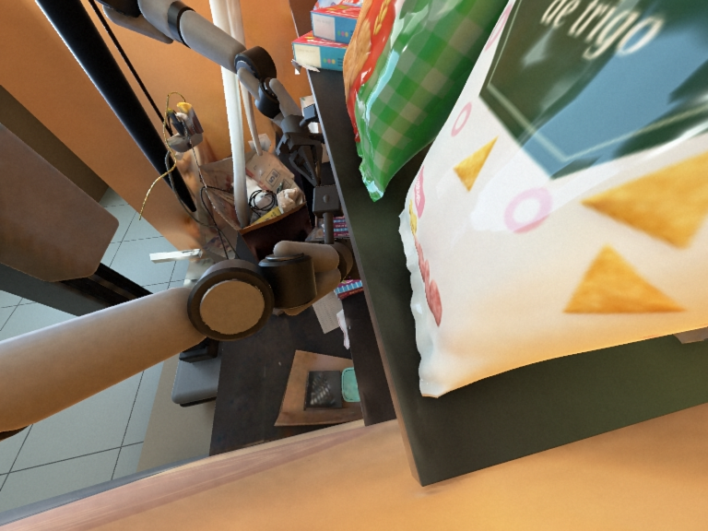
> Could you work out the distance between point 23,259 and point 678,345?
A) 1708 millimeters
B) 793 millimeters
B)
> Could you work out the distance between point 146,374 and point 362,186?
A) 1667 millimeters
B) 2490 millimeters
C) 1116 millimeters
A)
> Could you work out the distance between point 2,126 and point 452,90?
A) 280 millimeters
B) 433 millimeters
C) 670 millimeters
D) 181 millimeters
C)
> What is the depth value of point 452,90?
A) 26 millimeters
B) 13 millimeters
C) 54 millimeters
D) 110 millimeters
D)
> Estimate the camera's range to point 2,126.
A) 350 millimeters
B) 151 millimeters
C) 534 millimeters
D) 230 millimeters
A)
